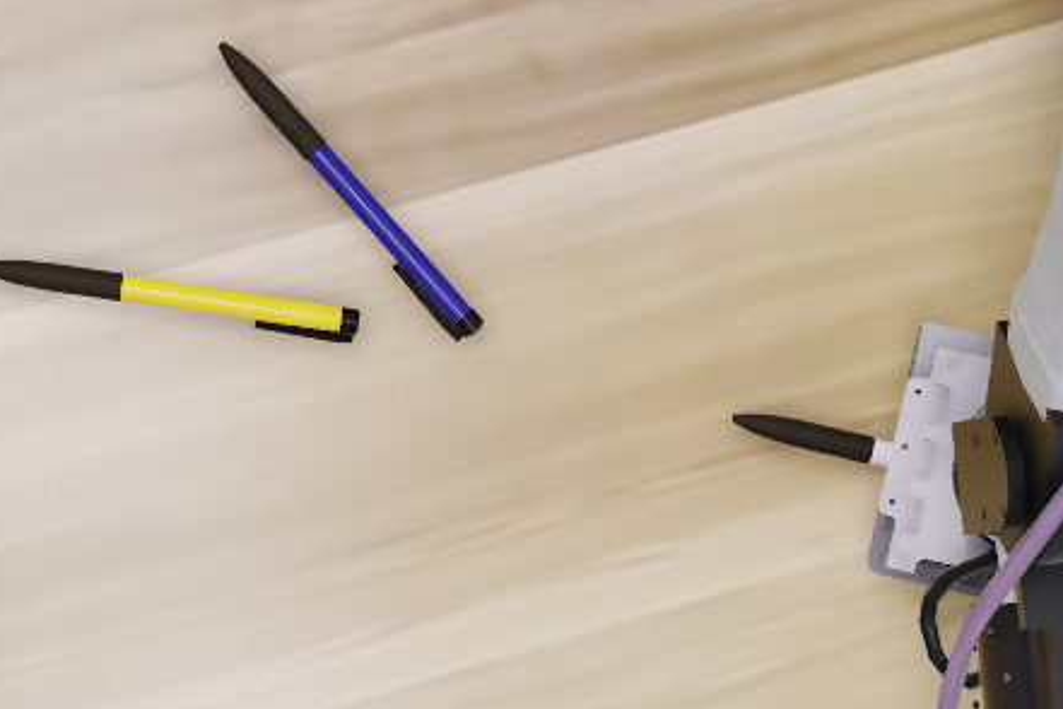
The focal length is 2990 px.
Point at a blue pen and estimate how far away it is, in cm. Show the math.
Position in the image: (437, 302)
Edges: (219, 46), (472, 334)
Size in the image = √((472 - 219)² + (334 - 46)²) = 383 px
Real size ≈ 14.6 cm
Depth = focal length × real size / size in the image = 2990 × 14.6 / 383 = 114.0 cm
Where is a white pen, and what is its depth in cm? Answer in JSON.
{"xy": [883, 452], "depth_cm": 114.9}
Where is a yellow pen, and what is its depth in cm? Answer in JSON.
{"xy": [304, 314], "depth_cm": 113.5}
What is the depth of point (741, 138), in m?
1.16
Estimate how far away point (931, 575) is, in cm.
107.2
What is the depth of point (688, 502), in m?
1.16
